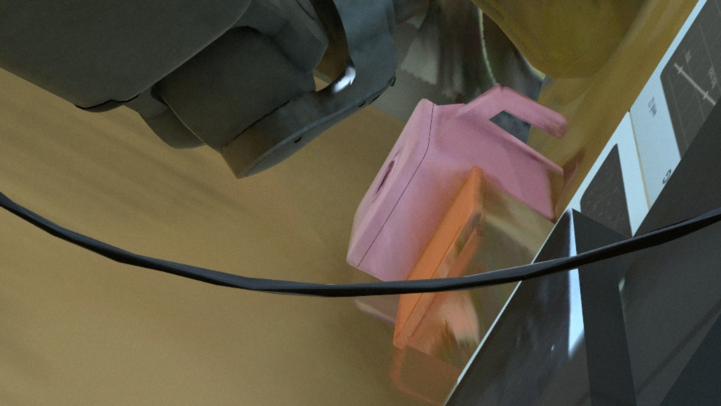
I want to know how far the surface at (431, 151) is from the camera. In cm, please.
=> 116.9 centimetres
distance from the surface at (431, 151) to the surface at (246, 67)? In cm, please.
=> 29.2 centimetres
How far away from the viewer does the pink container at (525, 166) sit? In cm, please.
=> 119.3 centimetres
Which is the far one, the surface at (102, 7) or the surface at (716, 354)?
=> the surface at (102, 7)
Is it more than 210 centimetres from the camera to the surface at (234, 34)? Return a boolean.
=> false
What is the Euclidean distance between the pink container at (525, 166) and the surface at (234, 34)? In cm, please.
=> 34.7 centimetres
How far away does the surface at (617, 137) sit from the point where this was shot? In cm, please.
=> 100.9 centimetres
